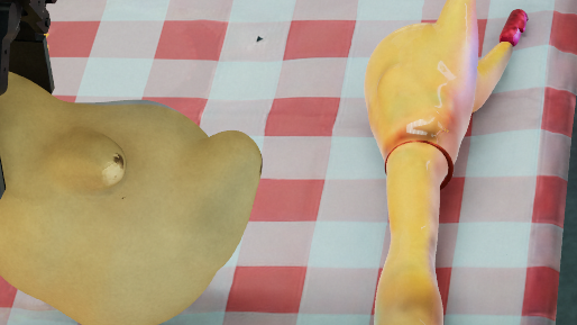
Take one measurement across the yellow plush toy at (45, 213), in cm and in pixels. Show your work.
Physical size ~ 10.1 cm
Edges: (20, 289), (82, 102)
Size in pixels = sqrt((82 - 20)**2 + (289 - 102)**2) = 197 px
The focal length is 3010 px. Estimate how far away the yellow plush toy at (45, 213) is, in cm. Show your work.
Depth = focal length * physical size / size in pixels = 3010 * 10.1 / 197 = 154.3 cm
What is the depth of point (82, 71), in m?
1.837
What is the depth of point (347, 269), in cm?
165.9
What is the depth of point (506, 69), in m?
1.780
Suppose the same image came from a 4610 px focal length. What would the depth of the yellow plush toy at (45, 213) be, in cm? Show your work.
Depth = focal length * physical size / size in pixels = 4610 * 10.1 / 197 = 236.4 cm
